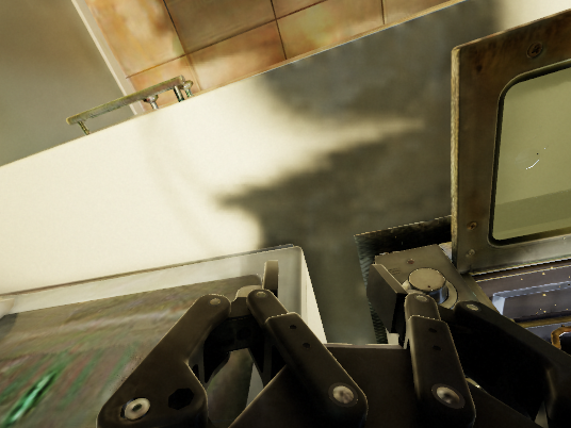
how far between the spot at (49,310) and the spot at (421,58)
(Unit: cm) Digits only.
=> 47.2
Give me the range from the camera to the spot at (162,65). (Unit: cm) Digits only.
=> 108.3
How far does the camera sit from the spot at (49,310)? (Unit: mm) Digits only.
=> 317
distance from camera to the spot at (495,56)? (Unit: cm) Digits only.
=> 17.9
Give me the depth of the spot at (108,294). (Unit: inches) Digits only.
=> 12.5
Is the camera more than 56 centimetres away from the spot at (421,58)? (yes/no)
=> No
